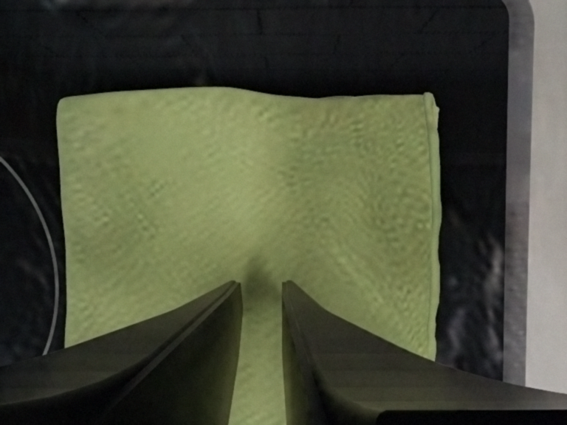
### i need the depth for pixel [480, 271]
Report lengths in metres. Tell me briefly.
0.125 m, roughly.

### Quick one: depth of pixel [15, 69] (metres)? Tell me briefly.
Its depth is about 0.122 m.

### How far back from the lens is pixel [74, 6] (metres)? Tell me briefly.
0.121 m.

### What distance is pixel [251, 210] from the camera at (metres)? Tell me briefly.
It's roughly 0.114 m from the lens.

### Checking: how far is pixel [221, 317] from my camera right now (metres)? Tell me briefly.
Close to 0.075 m.

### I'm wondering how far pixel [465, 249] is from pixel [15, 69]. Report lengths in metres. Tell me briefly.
Approximately 0.144 m.

